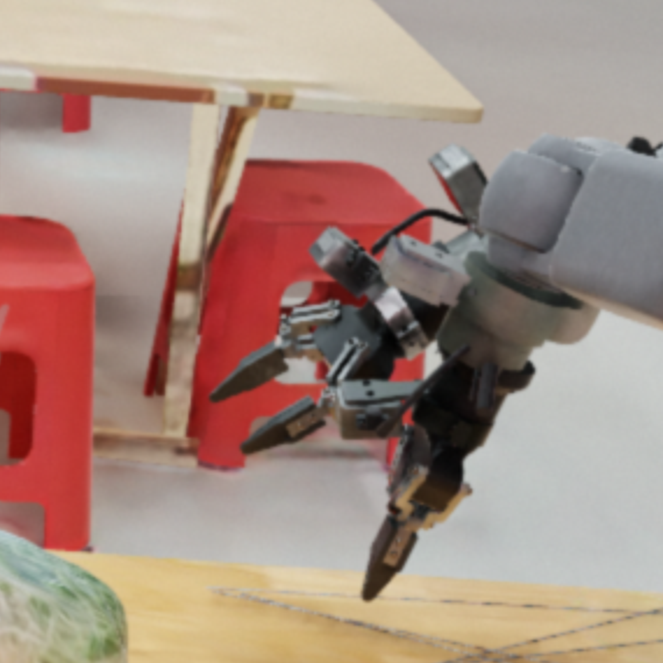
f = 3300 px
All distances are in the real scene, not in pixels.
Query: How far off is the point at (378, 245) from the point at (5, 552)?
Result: 1.3 ft.
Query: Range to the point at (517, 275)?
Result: 7.1 ft.
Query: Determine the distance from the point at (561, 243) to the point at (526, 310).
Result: 0.3 ft.
